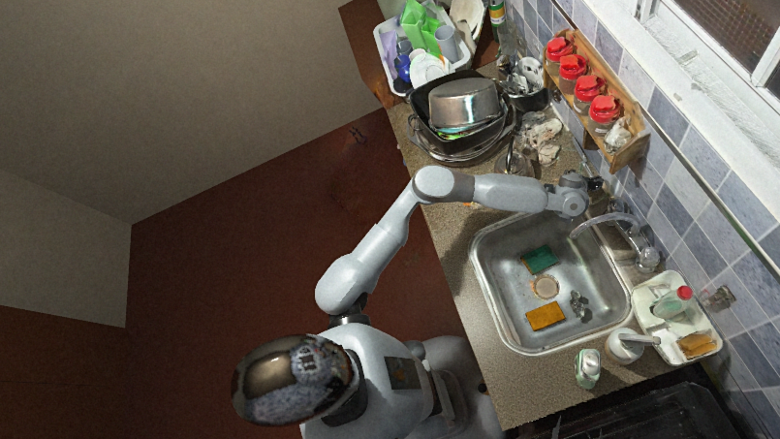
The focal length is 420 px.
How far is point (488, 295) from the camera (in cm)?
129.9
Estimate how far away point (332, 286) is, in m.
0.980
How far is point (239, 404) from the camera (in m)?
0.615
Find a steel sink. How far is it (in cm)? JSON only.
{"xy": [613, 288], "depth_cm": 126.7}
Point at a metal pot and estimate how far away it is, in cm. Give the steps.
Location: (469, 109)
Opposite edges: (429, 109), (497, 96)
Size in pixels = sqrt((497 - 429)**2 + (109 - 96)**2) = 69 px
Actual size ~ 23.7 cm
Depth = focal length * actual size / size in pixels = 420 * 23.7 / 69 = 144.3 cm
